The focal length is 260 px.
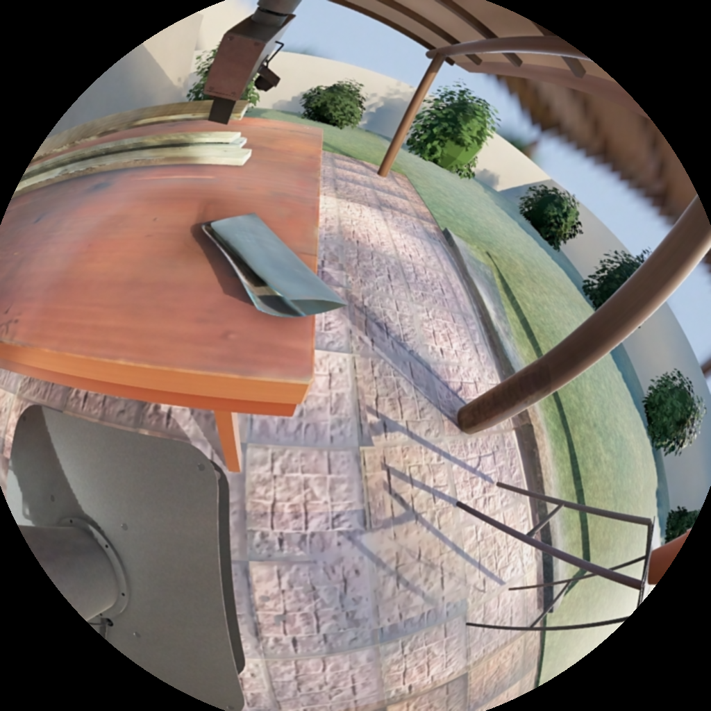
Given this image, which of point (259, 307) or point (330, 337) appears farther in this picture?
point (330, 337)

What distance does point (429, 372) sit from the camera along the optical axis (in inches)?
47.38

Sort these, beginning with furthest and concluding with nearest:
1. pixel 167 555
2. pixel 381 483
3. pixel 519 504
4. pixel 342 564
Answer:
pixel 519 504, pixel 381 483, pixel 342 564, pixel 167 555

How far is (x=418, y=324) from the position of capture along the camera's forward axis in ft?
4.431

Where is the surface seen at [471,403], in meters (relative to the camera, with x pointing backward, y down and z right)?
(-1.061, 0.210, 0.513)

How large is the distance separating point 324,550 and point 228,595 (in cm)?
38.9

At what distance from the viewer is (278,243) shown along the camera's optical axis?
17.8 cm

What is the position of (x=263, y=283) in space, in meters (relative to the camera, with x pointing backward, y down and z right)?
(-0.157, -0.046, -0.059)

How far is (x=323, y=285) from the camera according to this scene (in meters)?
0.169

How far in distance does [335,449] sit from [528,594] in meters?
1.291

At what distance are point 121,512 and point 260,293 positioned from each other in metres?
0.462

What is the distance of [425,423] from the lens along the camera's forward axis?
1049 mm

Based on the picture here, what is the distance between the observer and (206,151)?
23.8cm

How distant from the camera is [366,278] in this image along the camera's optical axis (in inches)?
55.26

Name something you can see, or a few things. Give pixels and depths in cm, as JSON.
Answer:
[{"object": "folded grey sheet", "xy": [271, 273], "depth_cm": 14.1}, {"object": "brown wooden pole", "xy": [562, 366], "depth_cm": 65.1}, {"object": "pine plank", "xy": [196, 109], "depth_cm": 20.0}]

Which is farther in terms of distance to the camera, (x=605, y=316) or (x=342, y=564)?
(x=342, y=564)

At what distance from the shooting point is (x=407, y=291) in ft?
4.825

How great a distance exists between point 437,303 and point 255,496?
1.382 metres
